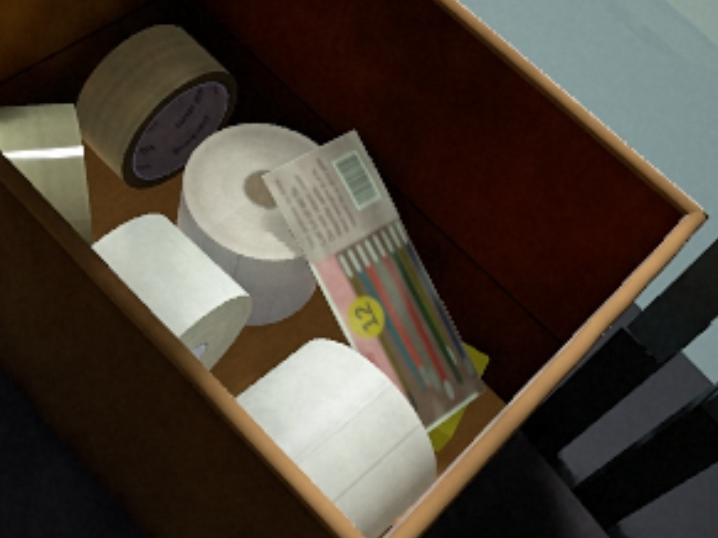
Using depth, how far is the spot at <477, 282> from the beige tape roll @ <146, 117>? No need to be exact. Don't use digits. twenty-two centimetres
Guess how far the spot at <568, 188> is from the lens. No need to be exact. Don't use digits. forty-seven centimetres
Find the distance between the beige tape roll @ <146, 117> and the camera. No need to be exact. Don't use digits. fifty-six centimetres
